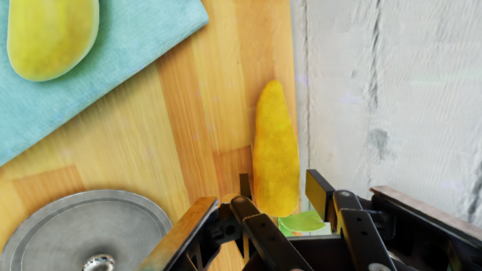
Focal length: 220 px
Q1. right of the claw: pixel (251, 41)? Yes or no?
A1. no

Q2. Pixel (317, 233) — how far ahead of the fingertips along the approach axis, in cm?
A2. 2.8 cm

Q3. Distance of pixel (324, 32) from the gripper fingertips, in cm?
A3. 11.1 cm

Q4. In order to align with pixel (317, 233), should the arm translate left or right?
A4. right

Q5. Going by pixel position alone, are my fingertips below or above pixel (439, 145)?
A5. below

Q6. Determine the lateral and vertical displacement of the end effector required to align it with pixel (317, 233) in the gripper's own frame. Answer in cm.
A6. 5.0 cm to the right; 7.2 cm down

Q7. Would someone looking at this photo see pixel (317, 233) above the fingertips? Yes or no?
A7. no

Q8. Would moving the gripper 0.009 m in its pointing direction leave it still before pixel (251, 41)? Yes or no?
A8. yes

